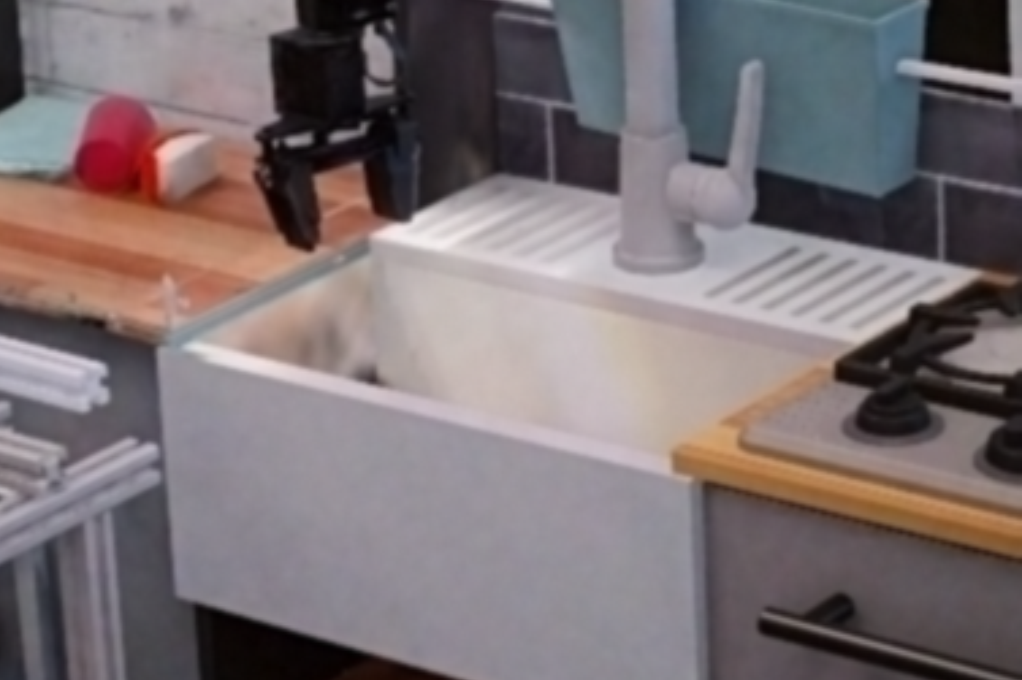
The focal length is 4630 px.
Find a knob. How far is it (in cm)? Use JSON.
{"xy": [904, 415], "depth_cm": 216.3}
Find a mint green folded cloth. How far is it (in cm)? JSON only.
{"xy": [14, 131], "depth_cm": 270.2}
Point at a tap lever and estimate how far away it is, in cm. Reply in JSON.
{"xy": [733, 196], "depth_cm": 239.1}
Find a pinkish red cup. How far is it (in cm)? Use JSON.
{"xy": [109, 136], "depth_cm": 259.3}
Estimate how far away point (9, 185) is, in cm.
262.8
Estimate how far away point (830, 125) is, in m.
2.382
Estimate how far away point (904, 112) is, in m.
2.378
